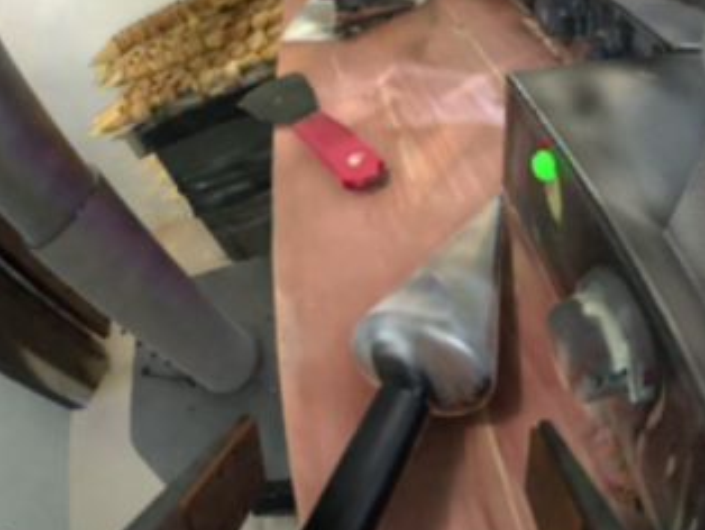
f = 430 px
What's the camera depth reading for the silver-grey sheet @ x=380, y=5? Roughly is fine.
About 17 in from the camera.
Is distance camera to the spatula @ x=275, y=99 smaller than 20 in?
Yes
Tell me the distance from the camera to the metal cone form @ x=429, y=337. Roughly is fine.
The metal cone form @ x=429, y=337 sits about 6 in away.
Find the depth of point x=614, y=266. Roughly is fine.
Approximately 5 in.
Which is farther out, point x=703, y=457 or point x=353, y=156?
Point x=353, y=156 is further.
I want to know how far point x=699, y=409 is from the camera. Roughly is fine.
It's roughly 3 in from the lens.
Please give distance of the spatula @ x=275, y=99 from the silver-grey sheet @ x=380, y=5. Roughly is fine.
Estimated: 7 in.
